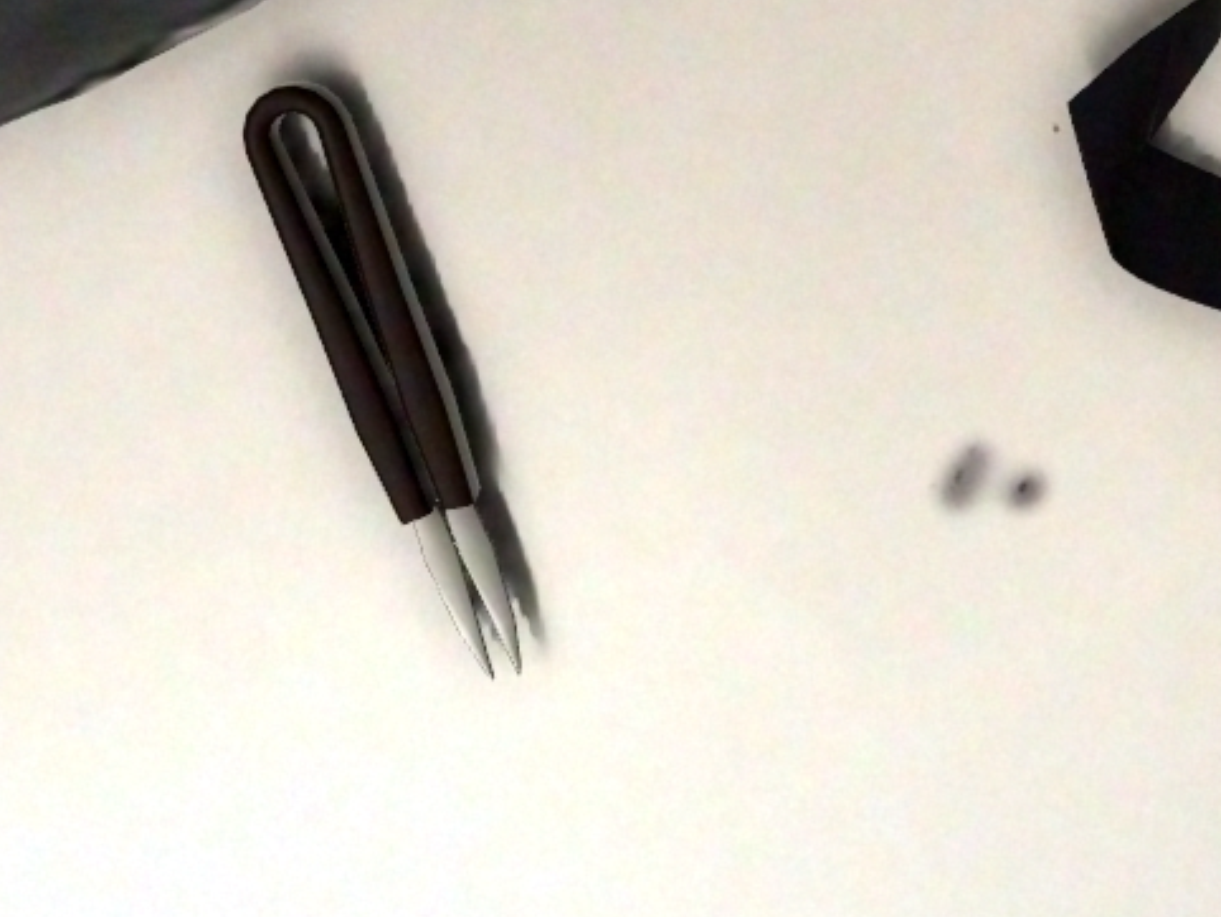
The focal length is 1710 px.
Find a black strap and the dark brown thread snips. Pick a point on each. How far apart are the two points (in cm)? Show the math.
Black strap: at (1164, 226), depth ≈ 26.4 cm
Dark brown thread snips: at (414, 482), depth ≈ 28.0 cm
Gap in the image plane ≈ 12.5 cm
Depth gap = 28.0 − 26.4 = 1.6 cm
Straight-line distance = √(gap in the image plane² + depth gap²) = √(12.5² + 1.6²) = 12.6 cm
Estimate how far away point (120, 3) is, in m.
0.230
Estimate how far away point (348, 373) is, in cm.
27.4
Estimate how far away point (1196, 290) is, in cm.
26.9
